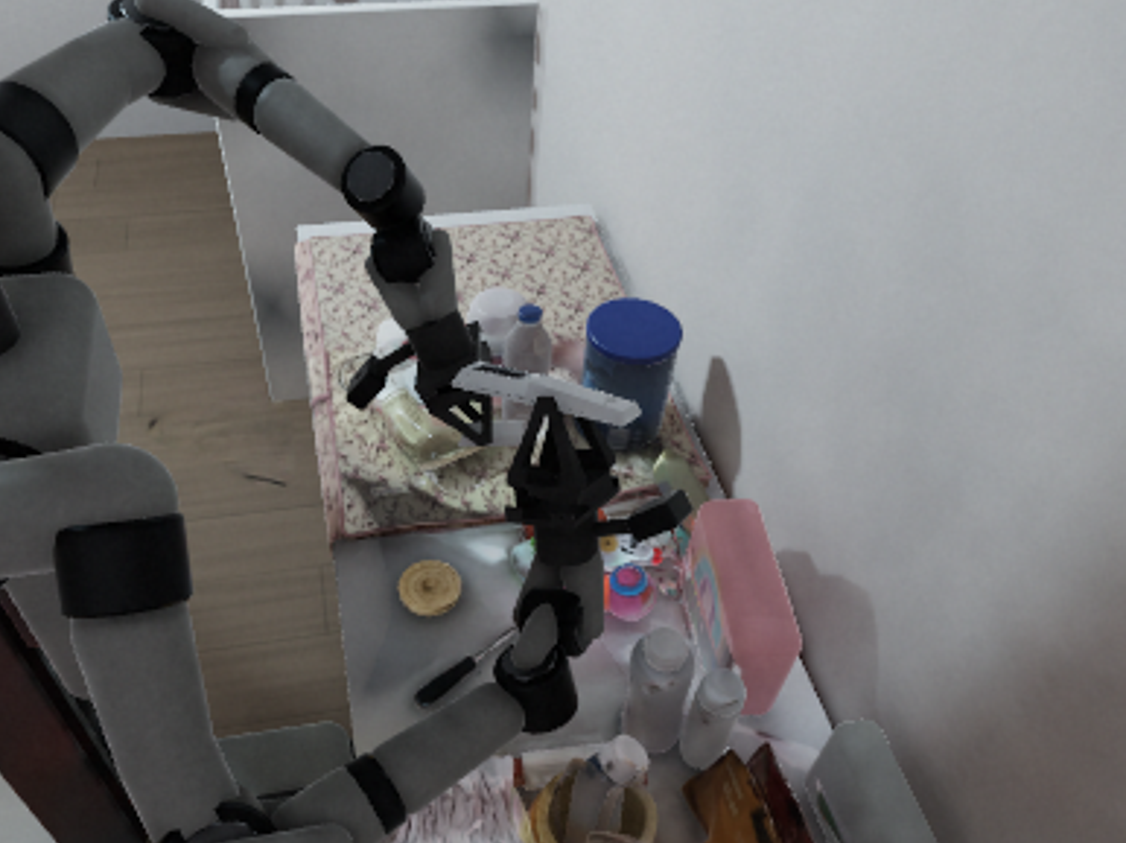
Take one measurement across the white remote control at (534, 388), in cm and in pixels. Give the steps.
Real size ~ 15.8 cm
Opposite edges: (460, 371), (640, 414)
Size in pixels = sqrt((640 - 460)**2 + (414 - 371)**2) = 185 px
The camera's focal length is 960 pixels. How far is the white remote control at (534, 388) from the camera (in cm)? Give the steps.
Depth = focal length * real size / size in pixels = 960 * 15.8 / 185 = 82.0 cm
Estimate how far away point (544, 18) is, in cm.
193.1
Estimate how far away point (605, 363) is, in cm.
120.9
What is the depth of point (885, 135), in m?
0.844
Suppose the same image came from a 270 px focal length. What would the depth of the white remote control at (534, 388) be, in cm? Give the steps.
Depth = focal length * real size / size in pixels = 270 * 15.8 / 185 = 23.1 cm
